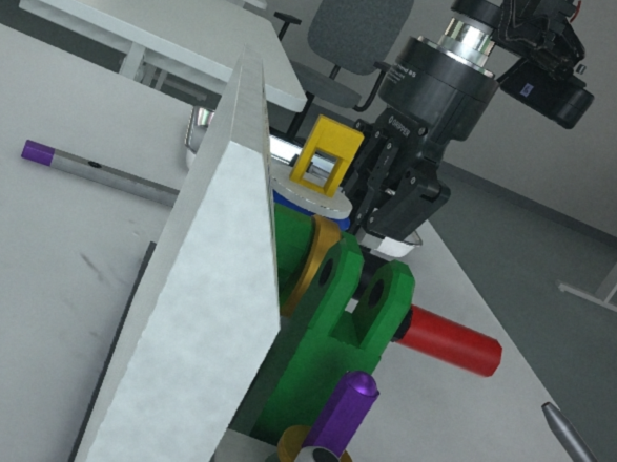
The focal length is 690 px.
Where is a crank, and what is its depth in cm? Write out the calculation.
Location: (444, 331)
Edge pixels: (441, 361), (457, 322)
Apparent size = √((457 - 441)² + (361 - 322)²) = 42 px
Actual size ≈ 1.7 cm
Distance = focal length × actual size / apparent size = 690 × 1.7 / 42 = 27.9 cm
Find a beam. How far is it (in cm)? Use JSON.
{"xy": [48, 160], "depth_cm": 47.3}
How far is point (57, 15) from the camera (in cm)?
115.9
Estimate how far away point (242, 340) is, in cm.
16.7
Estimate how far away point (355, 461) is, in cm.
32.6
